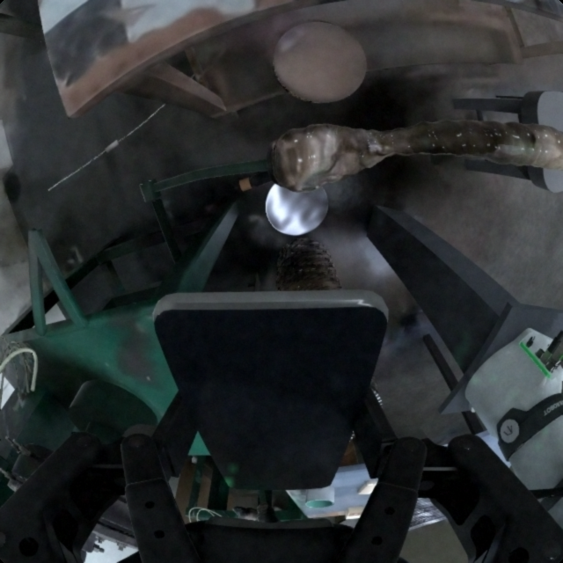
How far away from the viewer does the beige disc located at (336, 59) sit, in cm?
50.5 cm.

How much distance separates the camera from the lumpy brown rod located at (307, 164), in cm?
42.5 cm.

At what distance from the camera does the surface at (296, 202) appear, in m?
0.983 m.

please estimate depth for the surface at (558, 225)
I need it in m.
0.966 m.

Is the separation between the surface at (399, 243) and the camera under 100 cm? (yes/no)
Yes.

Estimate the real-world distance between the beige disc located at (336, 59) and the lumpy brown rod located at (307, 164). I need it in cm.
37.2 cm.

